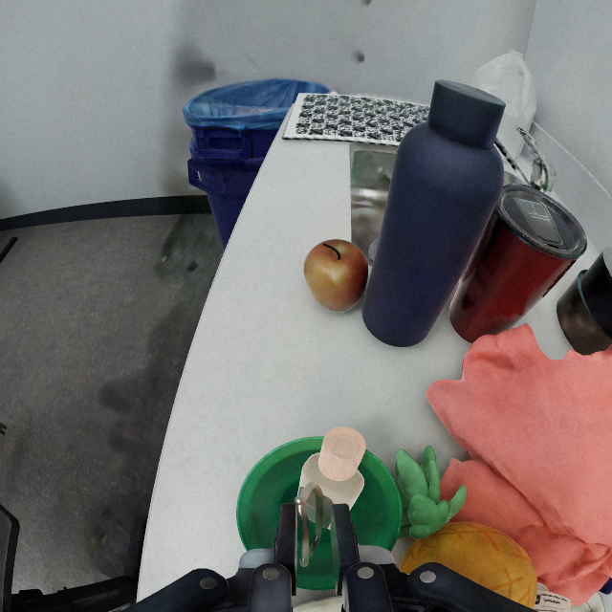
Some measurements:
Given the round fruit at [334, 274] and the dark blue bottle at [418, 256], return the one closer to the camera. dark blue bottle
What is the distance between the camera and the spot at pixel [111, 339] in mm? Digits only. 1275
Tell me the distance from the viewpoint to the spot at pixel [78, 344]. I need it in mm. Digits only. 1253
Depth of the spot at pixel [131, 106] from the viewer in mm? Digits only. 1219
depth from camera for the spot at pixel [167, 80]
I need it in mm. Digits only. 1122
